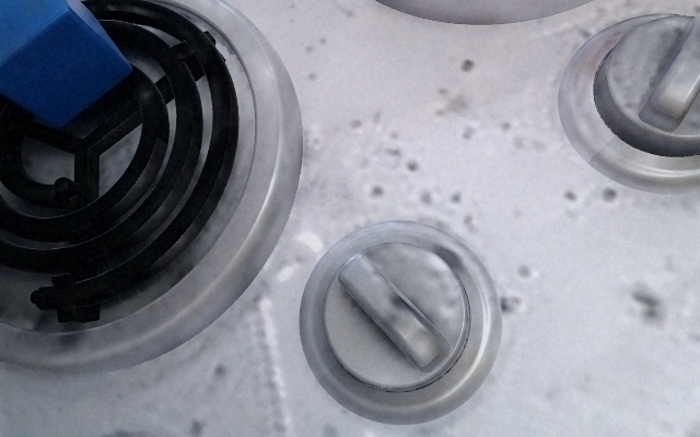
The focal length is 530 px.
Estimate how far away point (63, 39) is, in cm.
13.8
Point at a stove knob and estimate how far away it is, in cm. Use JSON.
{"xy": [380, 323], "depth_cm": 12.4}
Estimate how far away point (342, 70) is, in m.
0.170
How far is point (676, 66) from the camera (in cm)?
12.9
